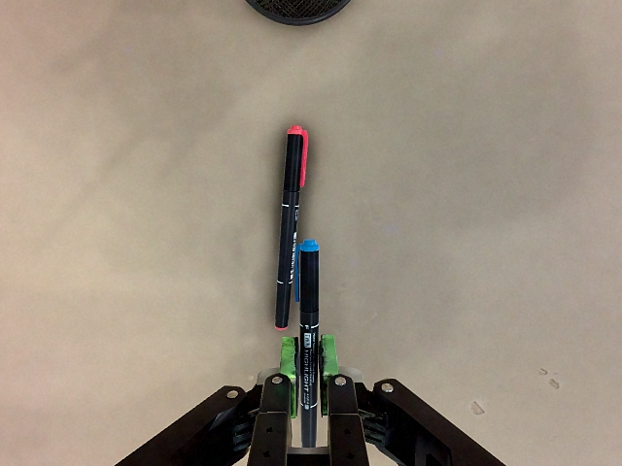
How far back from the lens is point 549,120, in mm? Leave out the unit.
186
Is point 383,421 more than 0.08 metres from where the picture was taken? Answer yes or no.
yes
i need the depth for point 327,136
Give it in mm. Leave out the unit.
188
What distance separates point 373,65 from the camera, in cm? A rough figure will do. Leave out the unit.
18
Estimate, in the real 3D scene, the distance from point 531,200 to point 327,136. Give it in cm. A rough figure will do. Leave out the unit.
14
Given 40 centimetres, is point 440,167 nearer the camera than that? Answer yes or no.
yes
